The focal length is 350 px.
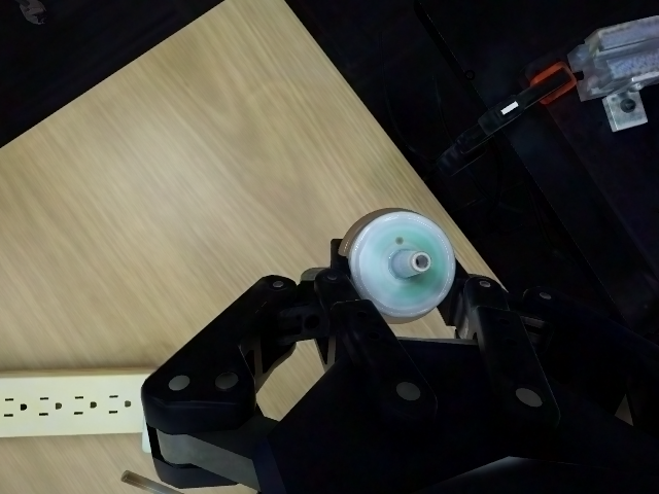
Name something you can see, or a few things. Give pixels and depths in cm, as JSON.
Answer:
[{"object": "thin rod", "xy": [148, 486], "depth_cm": 16.1}]

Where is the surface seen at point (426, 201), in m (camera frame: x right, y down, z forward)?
(0.096, -0.045, 0.352)

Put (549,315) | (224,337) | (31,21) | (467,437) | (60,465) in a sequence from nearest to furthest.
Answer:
(467,437), (224,337), (549,315), (60,465), (31,21)

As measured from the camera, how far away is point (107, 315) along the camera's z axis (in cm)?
33.3

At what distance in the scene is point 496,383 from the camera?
76 millimetres

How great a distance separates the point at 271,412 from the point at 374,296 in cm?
25.2

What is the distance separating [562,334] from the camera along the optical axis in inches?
4.80

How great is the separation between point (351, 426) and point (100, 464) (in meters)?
0.367

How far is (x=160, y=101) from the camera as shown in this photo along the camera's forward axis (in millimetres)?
350

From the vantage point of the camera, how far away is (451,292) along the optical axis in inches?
5.42

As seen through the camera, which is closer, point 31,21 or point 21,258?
point 21,258

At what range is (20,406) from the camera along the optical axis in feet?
0.982

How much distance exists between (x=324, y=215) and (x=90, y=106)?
0.253m

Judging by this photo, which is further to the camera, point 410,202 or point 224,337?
point 410,202

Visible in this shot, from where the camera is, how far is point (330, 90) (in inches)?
14.05

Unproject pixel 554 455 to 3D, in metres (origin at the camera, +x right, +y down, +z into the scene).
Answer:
(0.042, 0.039, 0.067)

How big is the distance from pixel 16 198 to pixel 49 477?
0.259 metres

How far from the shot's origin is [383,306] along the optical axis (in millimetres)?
130
